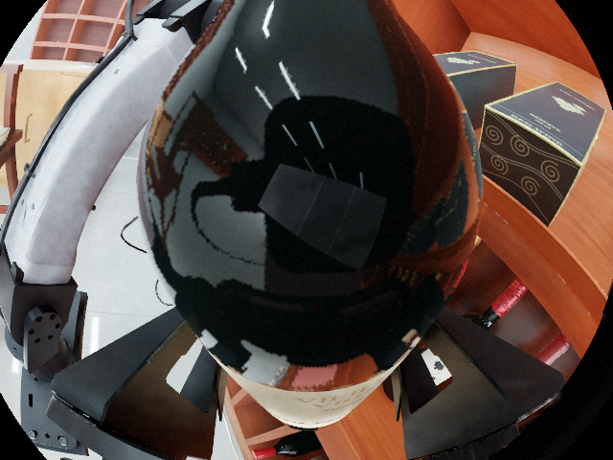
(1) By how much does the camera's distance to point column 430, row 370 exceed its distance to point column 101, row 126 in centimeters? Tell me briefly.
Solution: It's 19.2 cm farther away.
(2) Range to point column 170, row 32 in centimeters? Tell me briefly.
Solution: Looks like 9.3 cm.
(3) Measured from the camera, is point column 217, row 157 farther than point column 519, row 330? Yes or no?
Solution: No.
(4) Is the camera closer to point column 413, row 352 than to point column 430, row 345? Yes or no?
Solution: No.
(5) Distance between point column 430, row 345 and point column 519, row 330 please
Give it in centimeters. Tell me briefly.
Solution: I get 37.9 cm.
